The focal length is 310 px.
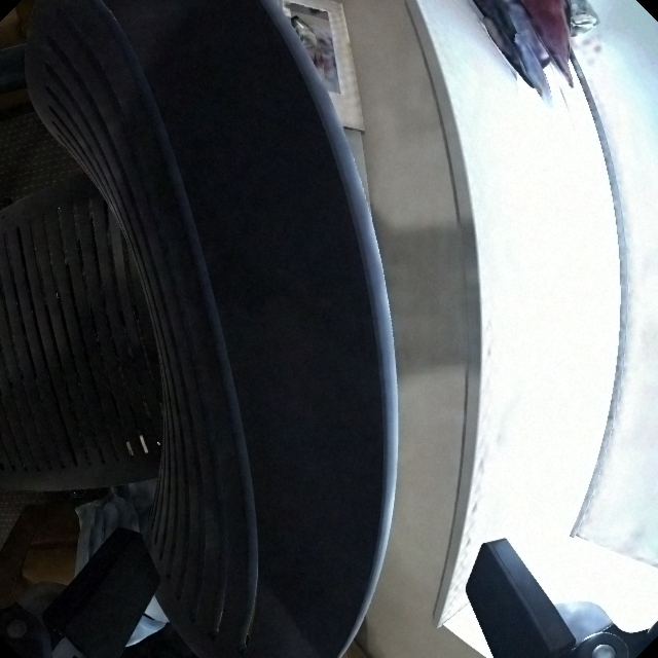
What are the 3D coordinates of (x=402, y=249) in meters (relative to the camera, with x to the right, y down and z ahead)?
(0.094, -0.102, 0.382)

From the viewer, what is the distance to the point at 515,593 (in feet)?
0.126

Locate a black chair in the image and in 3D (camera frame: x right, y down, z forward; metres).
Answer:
[225, 183], at (-0.027, -0.038, 0.072)

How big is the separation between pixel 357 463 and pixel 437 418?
335 mm

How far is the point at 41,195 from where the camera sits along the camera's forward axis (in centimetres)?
28.1

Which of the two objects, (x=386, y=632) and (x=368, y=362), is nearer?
(x=368, y=362)

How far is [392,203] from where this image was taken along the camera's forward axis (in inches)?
15.02

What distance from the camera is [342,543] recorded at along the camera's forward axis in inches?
2.99

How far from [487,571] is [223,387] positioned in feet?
0.328

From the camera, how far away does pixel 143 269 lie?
15.4cm

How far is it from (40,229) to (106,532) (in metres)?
0.418

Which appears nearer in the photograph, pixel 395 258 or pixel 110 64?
pixel 110 64

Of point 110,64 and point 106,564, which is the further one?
point 110,64

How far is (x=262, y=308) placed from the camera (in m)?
0.079

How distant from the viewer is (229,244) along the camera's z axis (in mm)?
80

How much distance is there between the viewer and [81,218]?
0.335 meters

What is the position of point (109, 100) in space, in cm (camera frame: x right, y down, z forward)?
(-9.8, -10.2, 8.7)

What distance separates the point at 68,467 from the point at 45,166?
864mm
